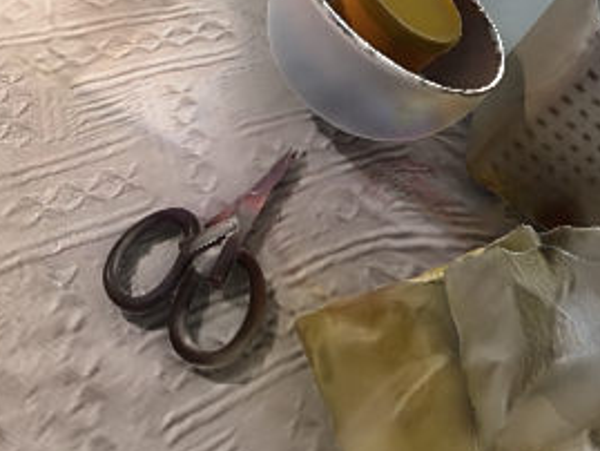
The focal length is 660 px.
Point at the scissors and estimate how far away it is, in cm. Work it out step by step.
Location: (213, 269)
Endpoints: (123, 232), (256, 259)
Apparent span = sqrt((256 - 123)^2 + (259 - 232)^2) = 136 px
True span: about 5.2 cm
Depth = focal length * true span / apparent span = 660 * 5.2 / 136 = 25.2 cm
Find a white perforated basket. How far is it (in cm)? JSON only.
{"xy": [598, 159], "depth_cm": 29.9}
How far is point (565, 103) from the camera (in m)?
0.284
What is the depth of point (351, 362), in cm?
22.3
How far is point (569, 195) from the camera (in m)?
0.322
